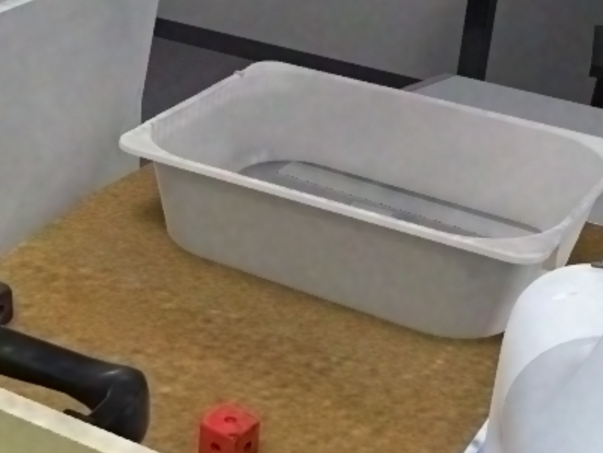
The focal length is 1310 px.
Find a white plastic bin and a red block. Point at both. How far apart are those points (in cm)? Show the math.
White plastic bin: pixel (391, 172), depth ≈ 138.7 cm
Red block: pixel (221, 441), depth ≈ 95.5 cm
Difference across the image ≈ 30.3 cm
Depth difference = 138.7 − 95.5 = 43.2 cm
Distance = √(difference across the image² + depth difference²) = √(30.3² + 43.2²) = 52.8 cm
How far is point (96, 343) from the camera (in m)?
1.112
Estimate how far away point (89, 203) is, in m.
1.342
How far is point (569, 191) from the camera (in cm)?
127.4
